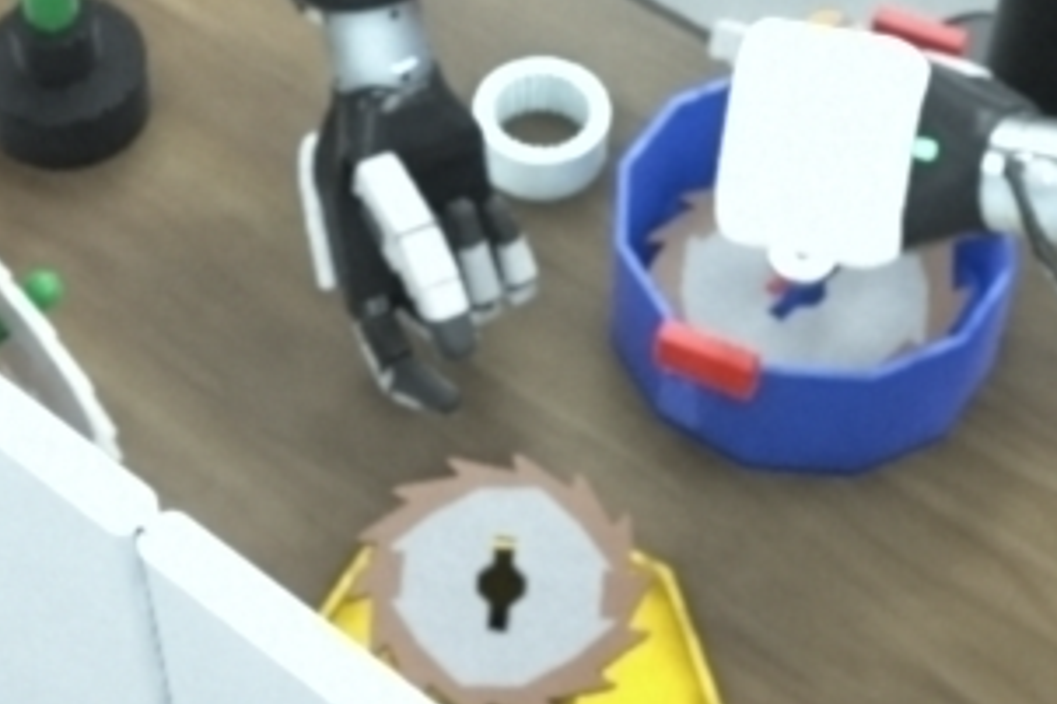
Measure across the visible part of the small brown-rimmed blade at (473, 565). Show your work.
Real span ≈ 11.4 cm
Opposite edges: (399, 509), (608, 666)
Span in the image = √((608 - 399)² + (666 - 509)²) = 261 px
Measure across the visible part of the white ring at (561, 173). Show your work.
Real span ≈ 7.5 cm
Opposite edges: (542, 60), (542, 199)
Span in the image = 199 - 60 = 139 px
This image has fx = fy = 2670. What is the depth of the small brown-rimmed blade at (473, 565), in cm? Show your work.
Distance = focal length · real span / span in the image = 2670 · 11.4 / 261 = 116.6 cm
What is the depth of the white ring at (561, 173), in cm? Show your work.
Distance = focal length · real span / span in the image = 2670 · 7.5 / 139 = 144.1 cm
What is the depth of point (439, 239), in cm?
119.4
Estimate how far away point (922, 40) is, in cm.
129.0
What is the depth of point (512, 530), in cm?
115.8
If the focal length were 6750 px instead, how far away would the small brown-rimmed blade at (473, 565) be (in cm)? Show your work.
Distance = focal length · real span / span in the image = 6750 · 11.4 / 261 = 294.8 cm
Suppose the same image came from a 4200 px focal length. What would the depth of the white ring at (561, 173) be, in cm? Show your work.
Distance = focal length · real span / span in the image = 4200 · 7.5 / 139 = 226.6 cm
